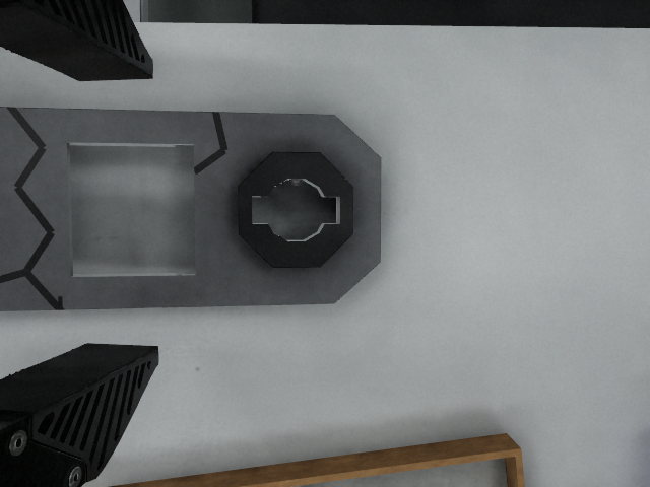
Along the viewing direction, how far away is the grey cover at (230, 240)? Reply in plain English.
Around 20.2 cm.
Tell me which of the point at (381, 445) and the point at (62, 185) sits nearer to the lens. Reply in plain English.
The point at (62, 185) is nearer.
distance from camera to the point at (614, 36)? Reply in plain English.
About 23.5 cm from the camera.
What's the depth to the point at (267, 359)? Reply in plain English.
I'd estimate 23.6 cm.
Where along the depth axis is the point at (120, 232), counting from the camera? Reply in plain English.
22.9 cm.
Estimate how far from the lens the point at (427, 249) is. Reply in plain English.
Approximately 23.6 cm.
What's the depth of the point at (378, 211) in this frame? Reply in plain English.
Roughly 20.8 cm from the viewpoint.
